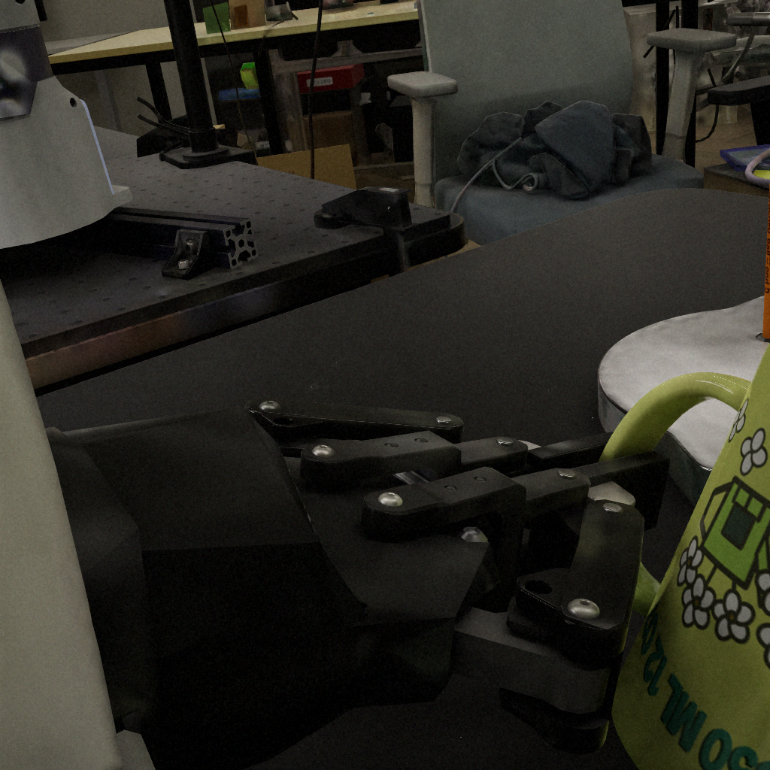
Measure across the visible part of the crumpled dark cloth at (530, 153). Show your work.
Physical size ≈ 38.7 cm
Edges: (457, 160), (650, 142)
Size in pixels = sqrt((650 - 457)^2 + (160 - 142)^2) = 194 px
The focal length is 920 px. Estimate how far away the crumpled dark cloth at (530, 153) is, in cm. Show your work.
Distance = focal length * physical size / size in pixels = 920 * 38.7 / 194 = 183.5 cm
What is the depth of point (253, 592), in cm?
15.4
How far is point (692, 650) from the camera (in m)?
0.192
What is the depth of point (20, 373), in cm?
9.5
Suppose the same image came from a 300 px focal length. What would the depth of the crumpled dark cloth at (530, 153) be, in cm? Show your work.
Distance = focal length * physical size / size in pixels = 300 * 38.7 / 194 = 59.8 cm
